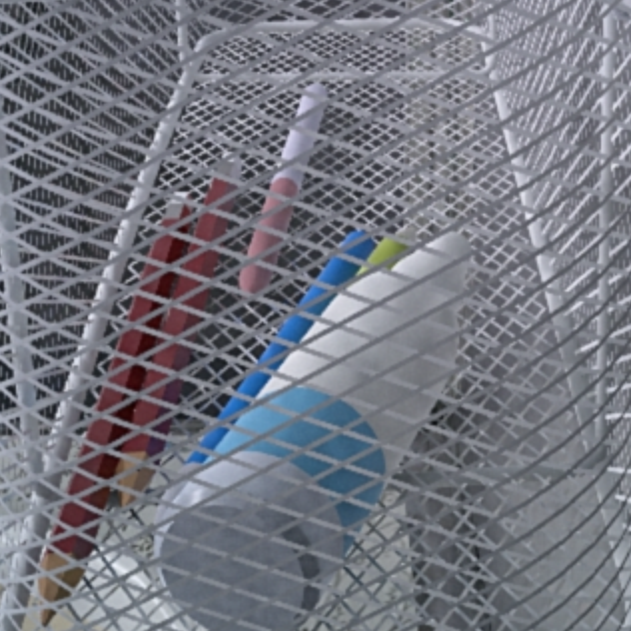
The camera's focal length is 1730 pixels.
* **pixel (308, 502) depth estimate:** 0.248 m
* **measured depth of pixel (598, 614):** 0.597 m
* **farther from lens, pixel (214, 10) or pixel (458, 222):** pixel (214, 10)
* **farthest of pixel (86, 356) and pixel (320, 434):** pixel (86, 356)
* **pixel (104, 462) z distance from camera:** 0.298 m
